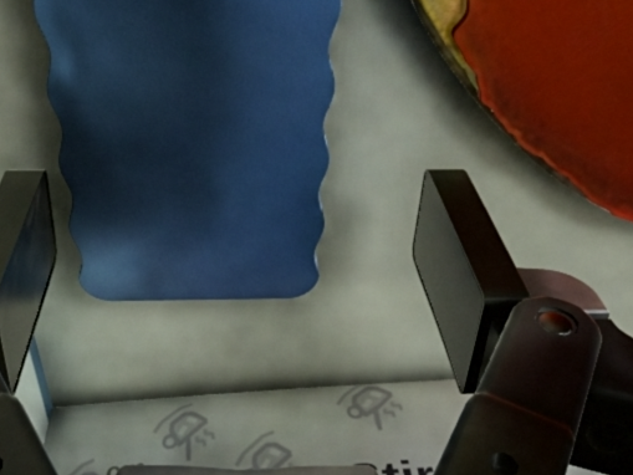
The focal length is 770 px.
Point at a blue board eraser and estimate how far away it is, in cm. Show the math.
Pixel: (183, 139)
Edges: (38, 25), (338, 21)
Apparent span = sqrt((338 - 38)^2 + (25 - 21)^2) = 300 px
Physical span: about 5.1 cm
Depth = focal length * physical span / apparent span = 770 * 5.1 / 300 = 13.1 cm
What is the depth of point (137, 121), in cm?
14.2
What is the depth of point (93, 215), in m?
0.154
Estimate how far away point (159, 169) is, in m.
0.148
